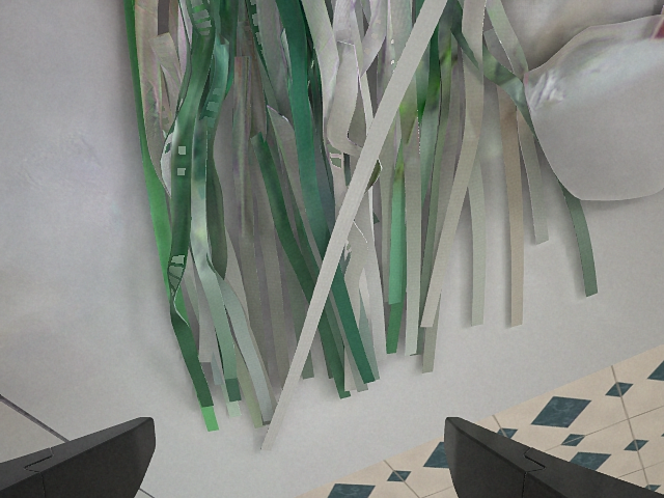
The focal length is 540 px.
What's the depth to the white strip at x=331, y=258 (cm)? Number only.
Answer: 31.0
how far is it the spot at pixel x=281, y=76 to the white strip at x=331, y=258
In cm, please. Number only.
Answer: 10.6
If I'm looking through this camera, how far away is the spot at pixel x=275, y=22 (cm)? Number only.
Answer: 24.4
Depth estimate for the spot at pixel x=430, y=169, please. In cm, please. Number only.
Answer: 32.0
Depth estimate for the spot at pixel x=438, y=183, please. In cm, please. Number only.
Answer: 33.0
